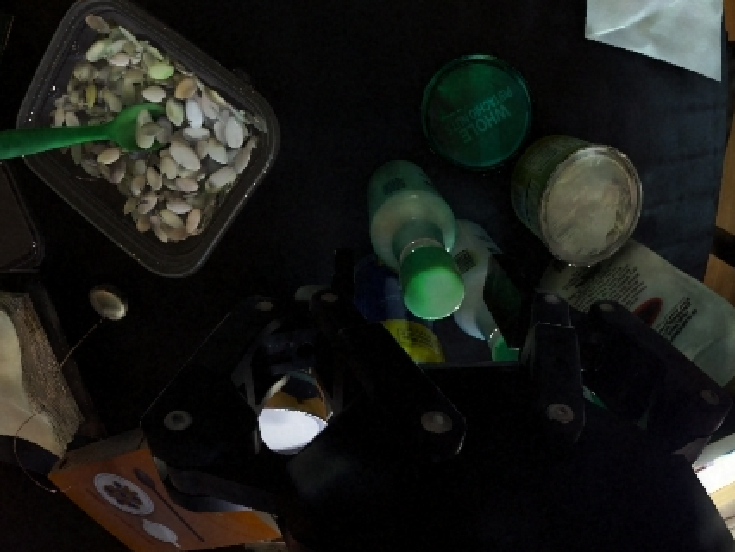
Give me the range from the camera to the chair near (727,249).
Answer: 56.1 cm
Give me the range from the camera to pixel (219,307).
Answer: 35.7 cm
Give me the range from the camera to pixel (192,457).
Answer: 7.2 cm
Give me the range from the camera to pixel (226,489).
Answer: 7.4 cm
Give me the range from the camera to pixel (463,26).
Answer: 26.1 cm
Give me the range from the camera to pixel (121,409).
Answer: 41.9 cm
